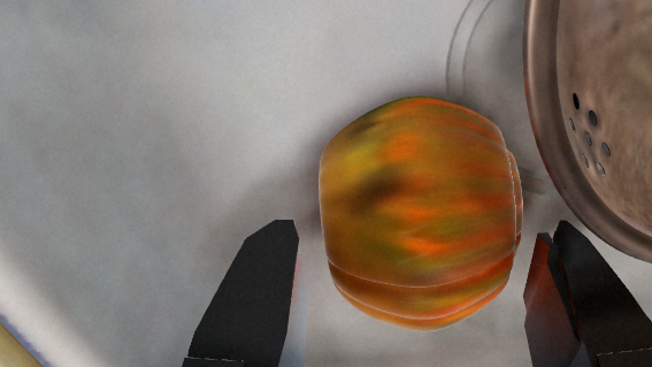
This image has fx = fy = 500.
How wide is the orange pumpkin like toy at (459, 199) where the fingers would close on it (mm)? Answer: 45 mm wide.
